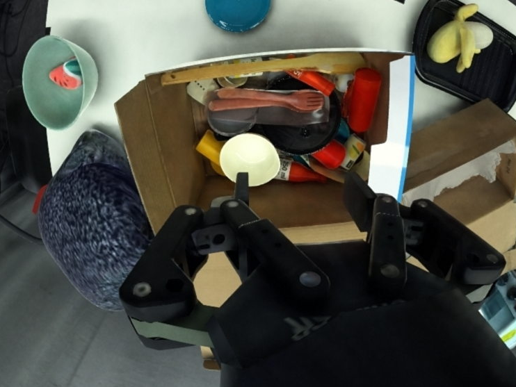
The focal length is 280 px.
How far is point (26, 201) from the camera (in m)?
1.09
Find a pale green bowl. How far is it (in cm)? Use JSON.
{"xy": [71, 104], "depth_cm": 44.7}
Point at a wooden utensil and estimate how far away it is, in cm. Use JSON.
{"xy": [334, 64], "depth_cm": 36.1}
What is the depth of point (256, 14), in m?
0.38
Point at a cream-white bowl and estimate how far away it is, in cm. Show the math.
Pixel: (255, 157)
Edges: (223, 172), (274, 147)
Apparent span = sqrt((274 - 223)^2 + (172 - 147)^2) = 57 px
Actual span ≈ 8.1 cm
Depth = focal length * actual span / apparent span = 280 * 8.1 / 57 = 39.8 cm
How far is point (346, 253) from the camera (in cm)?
9.5
